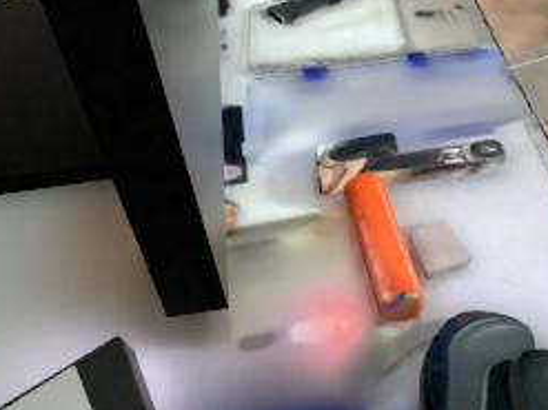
**What is the direct line distance between the orange tube at x=378, y=224 and the nail clipper at x=349, y=154? Answer in a sentence.**
A string stretched from the orange tube at x=378, y=224 to the nail clipper at x=349, y=154 would measure 5.3cm.

**The orange tube at x=378, y=224 — how wide is it in reality? Tell me briefly.**
In reality, the orange tube at x=378, y=224 is 1.7cm wide.

**The orange tube at x=378, y=224 or the black monitor at x=125, y=94, farther from camera? Answer in a sentence.**
In this photo, of the orange tube at x=378, y=224 and the black monitor at x=125, y=94, the more distant one is the orange tube.

